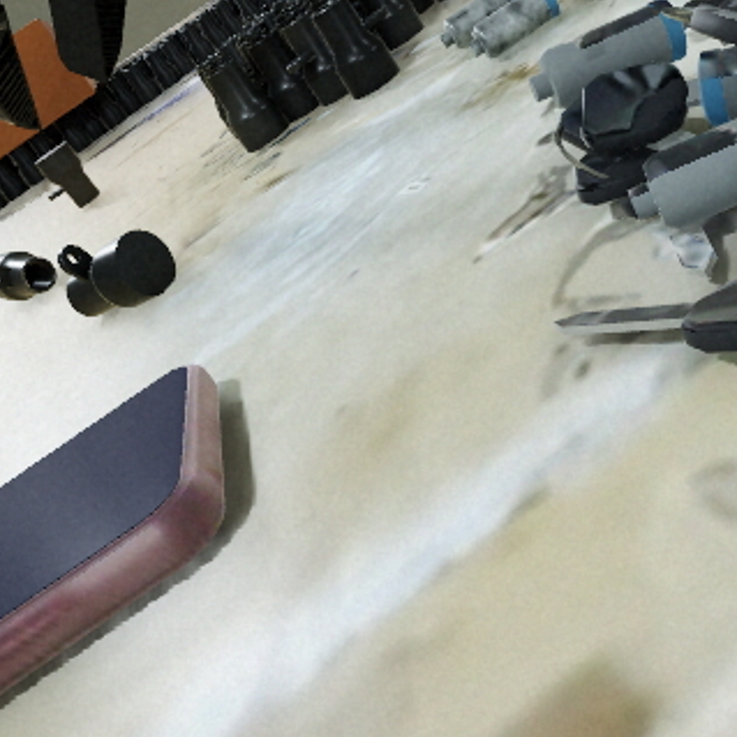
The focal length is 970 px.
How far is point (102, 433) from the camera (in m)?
0.234
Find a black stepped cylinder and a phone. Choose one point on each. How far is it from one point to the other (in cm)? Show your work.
Black stepped cylinder: at (31, 273), depth ≈ 50.8 cm
Phone: at (123, 500), depth ≈ 19.0 cm
Gap across the image ≈ 16.9 cm
Depth gap = 50.8 - 19.0 = 31.8 cm
Total distance = √(gap across the image² + depth gap²) = √(16.9² + 31.8²) = 36.0 cm
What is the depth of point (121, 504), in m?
0.189
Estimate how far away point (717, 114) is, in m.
0.184
